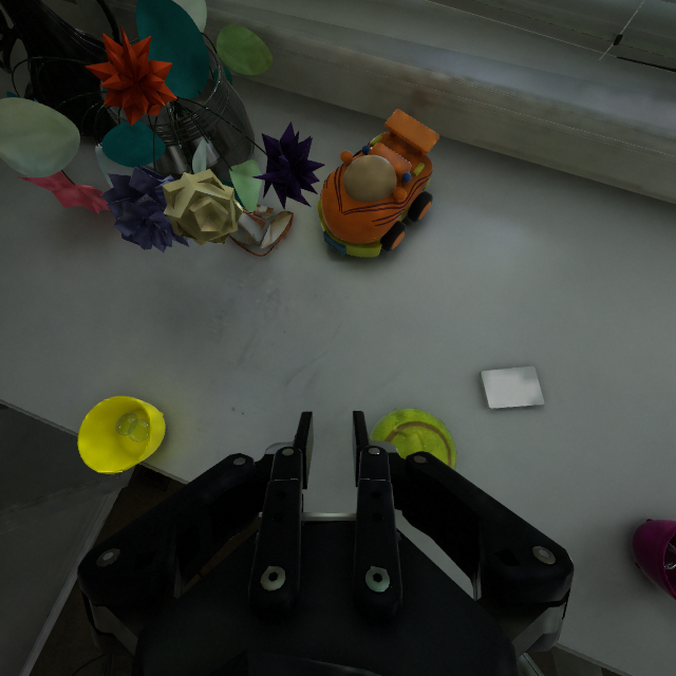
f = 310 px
Prompt: what correction lines the end effector up with the spot at (x=320, y=297)? horizontal and vertical
1) left 1.4 centimetres, up 6.0 centimetres
2) left 1.4 centimetres, down 6.0 centimetres
Response: 1)

Prompt: lateral offset of the yellow cup at (x=105, y=449) from the gripper fingers?
1) right 19.0 centimetres
2) left 19.0 centimetres
Response: 2)

Prompt: In the wrist view, how should the gripper be shifted to sit in line with the pink cup at (x=654, y=542)?
1) right 23.3 centimetres, up 10.6 centimetres
2) left 23.3 centimetres, down 10.6 centimetres
3) left 23.3 centimetres, up 10.6 centimetres
4) right 23.3 centimetres, down 10.6 centimetres
Response: 4)

Prompt: Work out where to send the fingers, relative to themselves, to reach the orange toy at (x=380, y=202).
1) left 3.9 centimetres, down 14.1 centimetres, forward 11.8 centimetres
2) left 3.9 centimetres, up 14.1 centimetres, forward 11.8 centimetres
3) right 3.9 centimetres, down 14.1 centimetres, forward 11.8 centimetres
4) right 3.9 centimetres, up 14.1 centimetres, forward 11.8 centimetres
Response: 4)

Prompt: How far forward along the tool axis does the pink cup at (x=654, y=542) sit relative to the gripper's fingertips?
Response: 2.4 centimetres.

Prompt: How far left or right should I steer the arm to line up with the colourful flower decoration at (x=192, y=109)?
1) right 15.2 centimetres
2) left 15.2 centimetres
Response: 2)

Prompt: Which side of the fingers is the white rectangular tile on, and how far over?
1) right 15.7 centimetres
2) left 15.7 centimetres
Response: 1)

